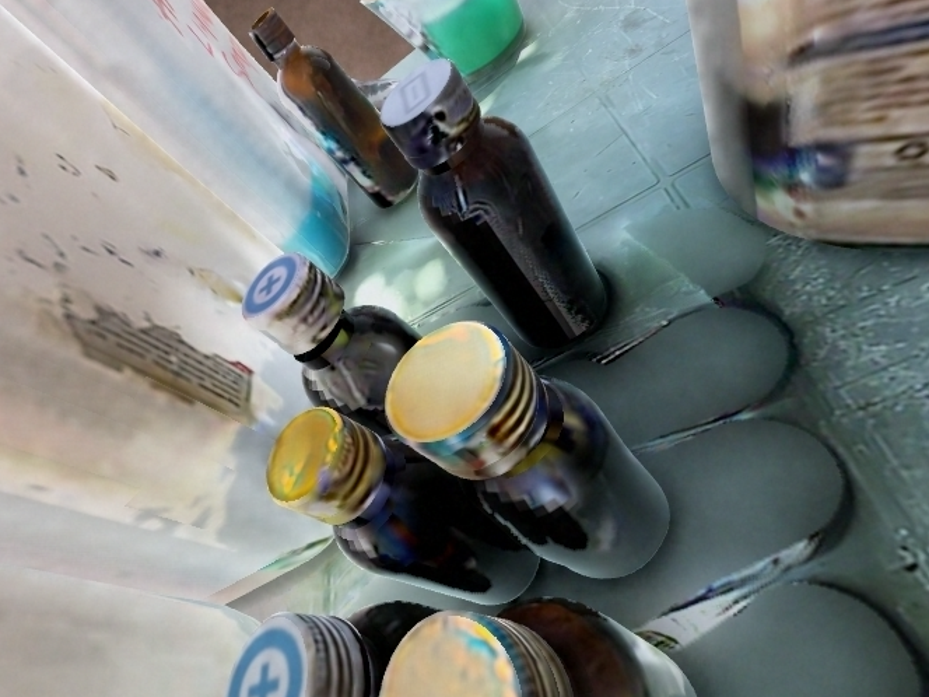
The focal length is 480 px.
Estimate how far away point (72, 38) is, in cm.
23.7
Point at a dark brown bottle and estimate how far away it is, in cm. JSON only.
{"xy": [507, 181], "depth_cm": 16.1}
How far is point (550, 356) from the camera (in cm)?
22.9
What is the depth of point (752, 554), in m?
0.150
